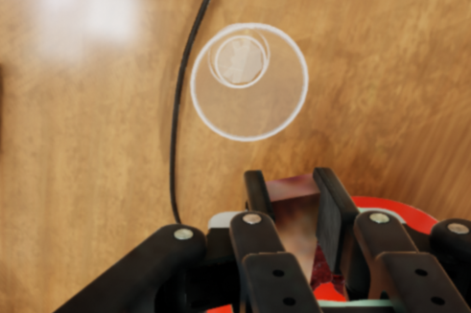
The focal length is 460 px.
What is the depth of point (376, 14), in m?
0.227
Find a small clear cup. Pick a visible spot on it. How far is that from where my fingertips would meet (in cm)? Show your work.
Where the fingertips would meet: at (285, 192), depth ≈ 16.7 cm
Small clear cup: at (243, 93), depth ≈ 22.6 cm
Forward = object depth - fingertip depth = 22.6 - 16.7 = 5.9 cm
Right of the fingertips ≈ -1.0 cm
Down from the fingertips ≈ -5.1 cm
Distance = √(forward² + right² + down²) = √(5.9² + (-1.0)² + (-5.1)²) = 7.9 cm
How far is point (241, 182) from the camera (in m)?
0.272
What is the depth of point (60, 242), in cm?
29.2
